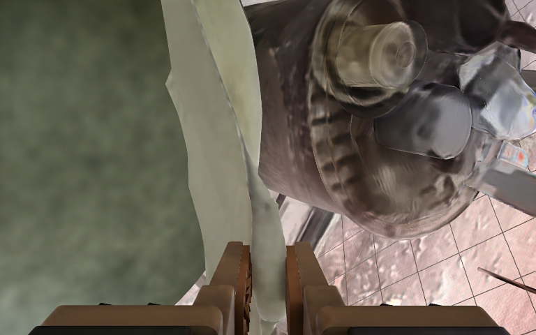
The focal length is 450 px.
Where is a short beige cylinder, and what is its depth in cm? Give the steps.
Position in the image: (368, 63)
Edge pixels: (336, 54), (426, 54)
Span in the image = 426 - 336 = 90 px
Actual span: about 10.0 cm
Depth = focal length * actual span / span in the image = 450 * 10.0 / 90 = 50.0 cm
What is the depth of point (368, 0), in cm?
50.7
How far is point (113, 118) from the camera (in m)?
0.35
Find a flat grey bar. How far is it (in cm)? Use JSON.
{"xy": [493, 174], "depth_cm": 63.4}
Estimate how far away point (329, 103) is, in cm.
52.5
